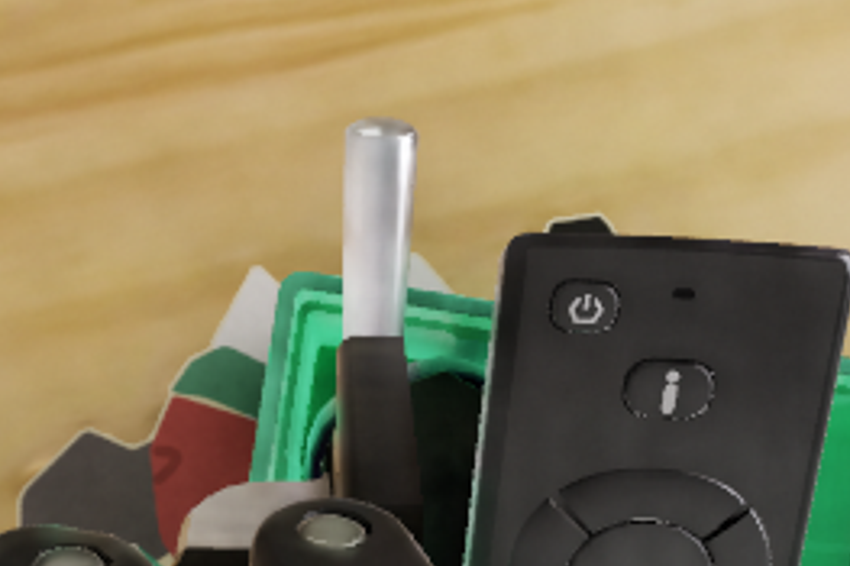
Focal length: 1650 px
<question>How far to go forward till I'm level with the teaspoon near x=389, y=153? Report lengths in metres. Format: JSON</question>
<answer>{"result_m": 0.014}</answer>
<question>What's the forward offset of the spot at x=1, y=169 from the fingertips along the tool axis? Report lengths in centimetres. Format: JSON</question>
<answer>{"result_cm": 8.6}</answer>
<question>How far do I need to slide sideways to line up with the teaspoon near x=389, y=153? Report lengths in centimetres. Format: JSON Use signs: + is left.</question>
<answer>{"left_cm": 2.5}</answer>
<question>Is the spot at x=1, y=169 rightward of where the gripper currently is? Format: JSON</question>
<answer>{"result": false}</answer>
